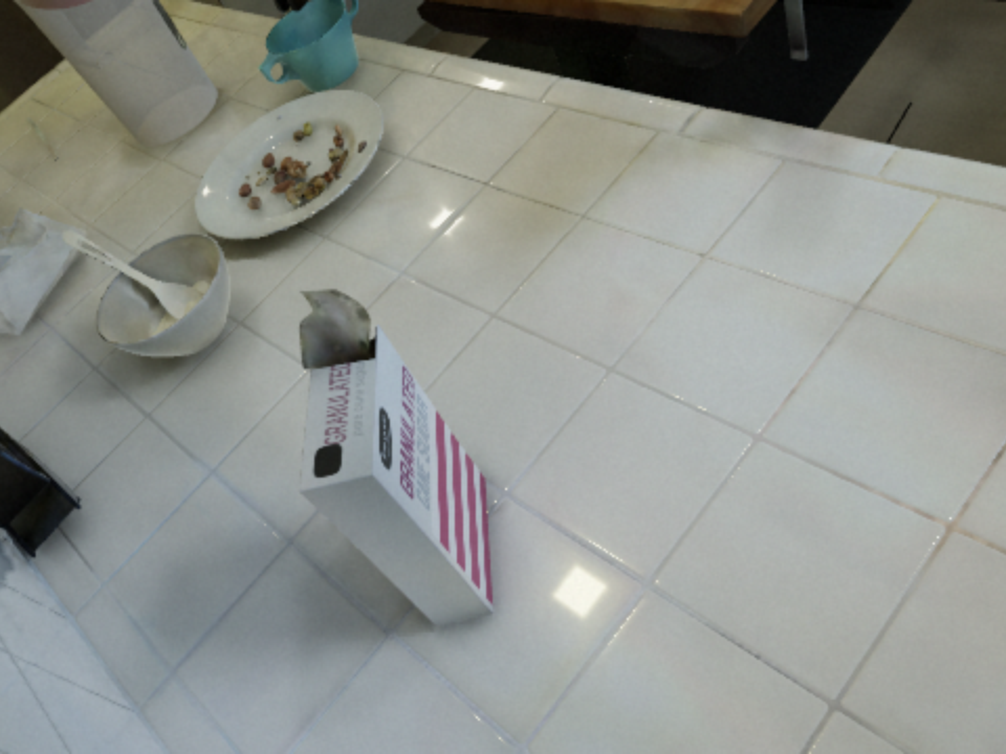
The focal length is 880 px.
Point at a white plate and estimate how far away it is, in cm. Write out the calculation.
Location: (221, 218)
Endpoints: (200, 224), (378, 104)
Size in pixels = sqrt((378 - 200)**2 + (224 - 104)**2) = 215 px
Real size ~ 21.1 cm
Depth = focal length * real size / size in pixels = 880 * 21.1 / 215 = 86.4 cm
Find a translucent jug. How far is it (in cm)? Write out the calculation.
Location: (145, 68)
Endpoints: (85, 81), (165, 12)
Size in pixels = sqrt((165 - 85)**2 + (81 - 12)**2) = 106 px
Real size ~ 11.8 cm
Depth = focal length * real size / size in pixels = 880 * 11.8 / 106 = 98.0 cm
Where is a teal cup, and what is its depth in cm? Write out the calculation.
Location: (319, 45)
Endpoints: (266, 46), (356, 46)
Size in pixels = 356 - 266 = 90 px
Real size ~ 10.0 cm
Depth = focal length * real size / size in pixels = 880 * 10.0 / 90 = 97.8 cm
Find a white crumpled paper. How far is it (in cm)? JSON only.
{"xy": [9, 262], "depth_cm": 91.8}
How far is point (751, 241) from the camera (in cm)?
61.7
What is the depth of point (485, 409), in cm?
61.9
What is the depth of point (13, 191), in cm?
113.4
